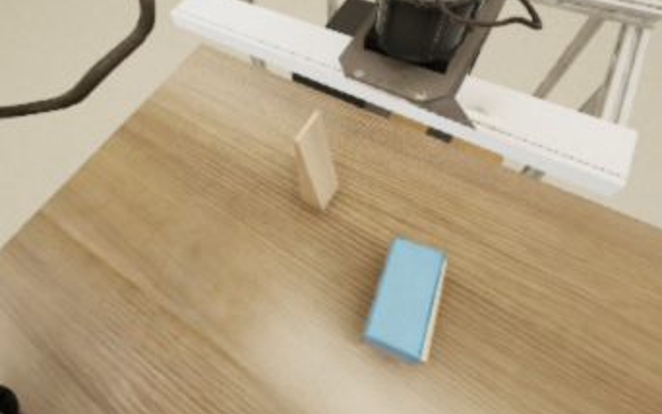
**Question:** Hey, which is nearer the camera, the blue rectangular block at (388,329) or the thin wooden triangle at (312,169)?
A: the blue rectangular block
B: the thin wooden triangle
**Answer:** A

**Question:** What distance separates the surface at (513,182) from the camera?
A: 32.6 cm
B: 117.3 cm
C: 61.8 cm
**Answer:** A

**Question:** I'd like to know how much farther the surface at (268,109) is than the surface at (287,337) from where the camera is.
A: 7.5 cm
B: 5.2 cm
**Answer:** A

